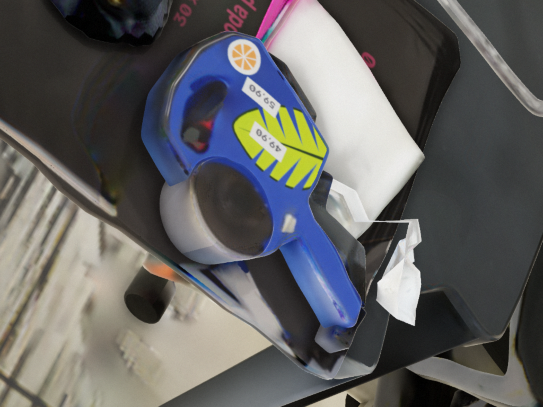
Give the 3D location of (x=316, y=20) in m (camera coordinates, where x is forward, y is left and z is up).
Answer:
(1.415, -0.034, 0.139)

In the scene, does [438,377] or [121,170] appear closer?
[121,170]

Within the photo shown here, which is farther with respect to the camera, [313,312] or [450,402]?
[450,402]

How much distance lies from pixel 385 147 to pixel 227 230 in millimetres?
203

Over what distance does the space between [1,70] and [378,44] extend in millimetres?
343

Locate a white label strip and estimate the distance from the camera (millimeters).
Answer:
(403, 277), 1390 millimeters

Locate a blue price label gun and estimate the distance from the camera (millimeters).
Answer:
(241, 99), 1310 millimeters

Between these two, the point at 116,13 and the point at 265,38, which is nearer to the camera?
the point at 116,13

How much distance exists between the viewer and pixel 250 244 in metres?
1.286

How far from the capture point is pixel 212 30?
4.464ft

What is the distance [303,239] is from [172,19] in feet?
0.604

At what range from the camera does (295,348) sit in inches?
53.12

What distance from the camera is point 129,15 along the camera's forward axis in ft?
4.224

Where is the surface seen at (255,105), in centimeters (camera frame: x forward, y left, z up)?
(131.7, 1.1, 7.0)

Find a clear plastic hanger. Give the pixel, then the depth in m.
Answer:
[496,64], 1.537 m

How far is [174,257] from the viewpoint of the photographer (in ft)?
4.264

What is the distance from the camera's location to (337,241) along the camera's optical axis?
53.46 inches

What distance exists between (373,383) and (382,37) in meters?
0.725

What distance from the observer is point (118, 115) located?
4.246 feet

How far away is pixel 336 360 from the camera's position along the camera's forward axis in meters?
1.371
